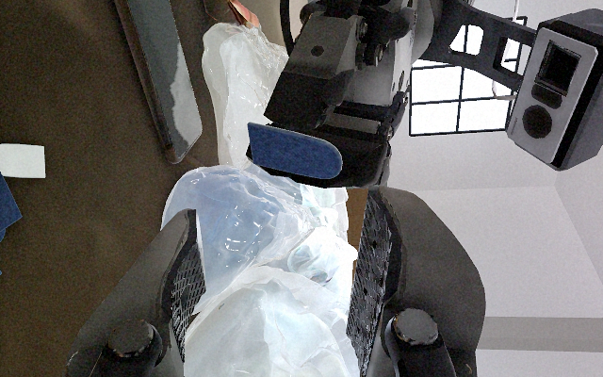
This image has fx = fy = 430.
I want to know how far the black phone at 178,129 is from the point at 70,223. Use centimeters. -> About 16.2 cm.
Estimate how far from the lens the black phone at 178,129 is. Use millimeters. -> About 422 mm.
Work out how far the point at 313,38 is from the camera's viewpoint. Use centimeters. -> About 16.6 cm.
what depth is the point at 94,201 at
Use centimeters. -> About 31.2 cm.
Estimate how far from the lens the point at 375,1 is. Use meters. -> About 0.199 m.
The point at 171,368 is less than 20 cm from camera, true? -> Yes.
